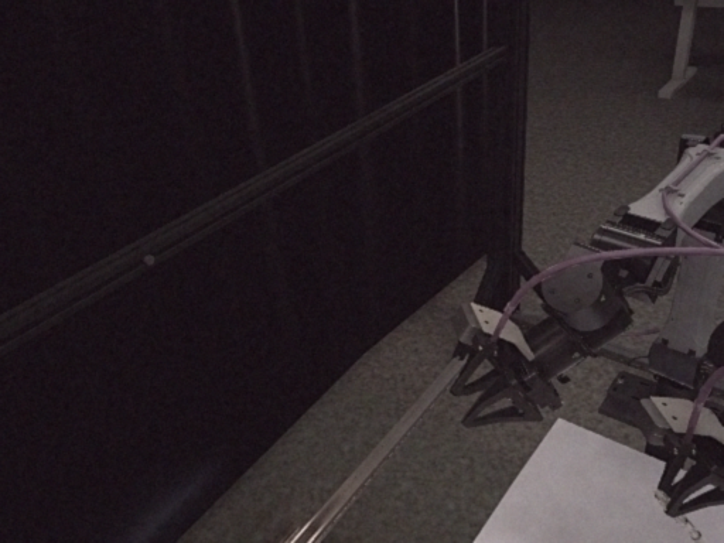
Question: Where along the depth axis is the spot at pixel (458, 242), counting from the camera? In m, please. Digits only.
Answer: 2.43

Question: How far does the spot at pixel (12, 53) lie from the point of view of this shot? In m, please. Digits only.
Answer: 1.06

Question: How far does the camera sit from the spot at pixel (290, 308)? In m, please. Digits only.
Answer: 1.83

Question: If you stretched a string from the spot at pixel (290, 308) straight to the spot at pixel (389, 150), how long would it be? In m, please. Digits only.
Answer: 0.56

